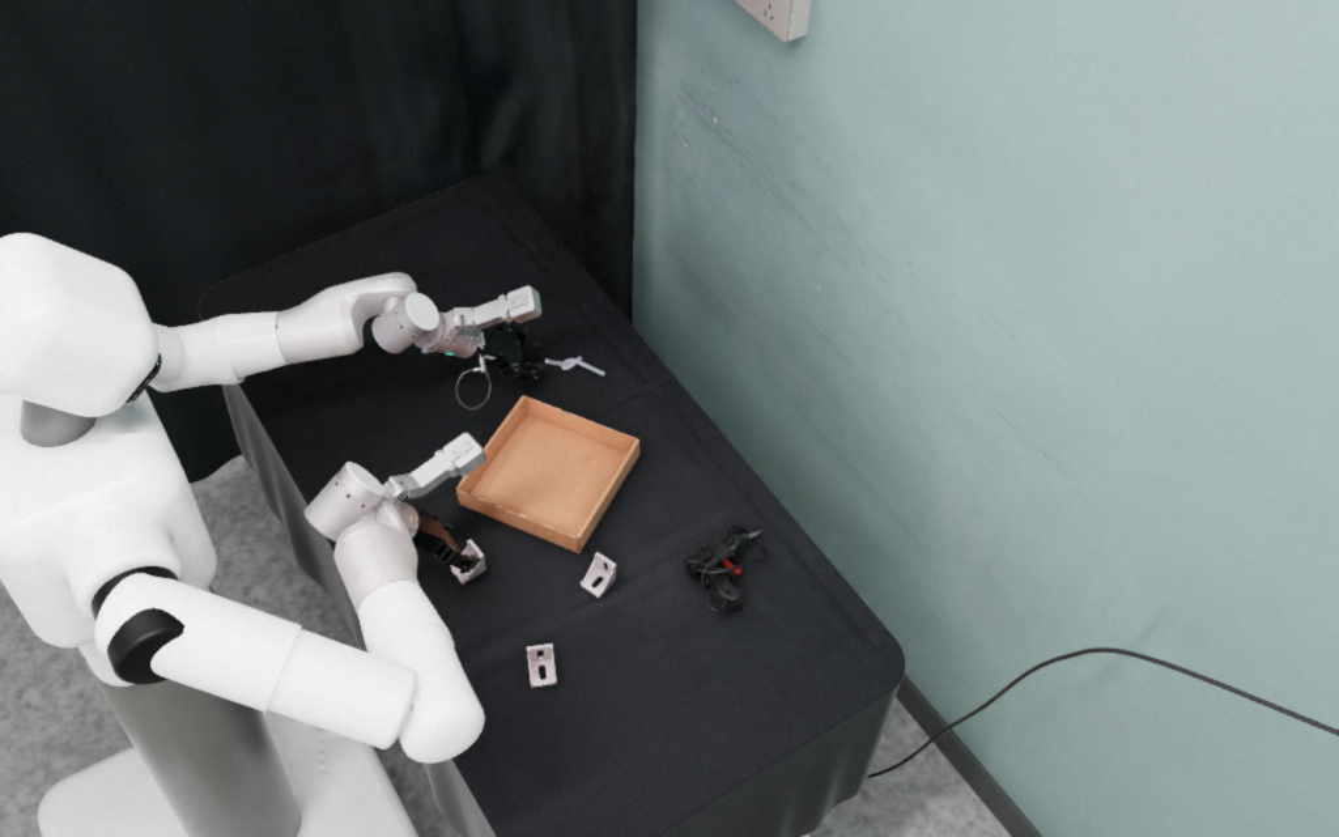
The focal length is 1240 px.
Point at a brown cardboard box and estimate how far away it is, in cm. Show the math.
Location: (542, 491)
Endpoints: (486, 446), (613, 498)
Size in pixels = √((613 − 486)² + (498 − 446)²) = 137 px
True size ≈ 21.2 cm
Distance from the camera = focal length × true size / size in pixels = 1240 × 21.2 / 137 = 191.9 cm
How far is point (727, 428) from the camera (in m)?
2.641
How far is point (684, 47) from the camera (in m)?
2.118
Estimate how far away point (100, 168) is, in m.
2.127
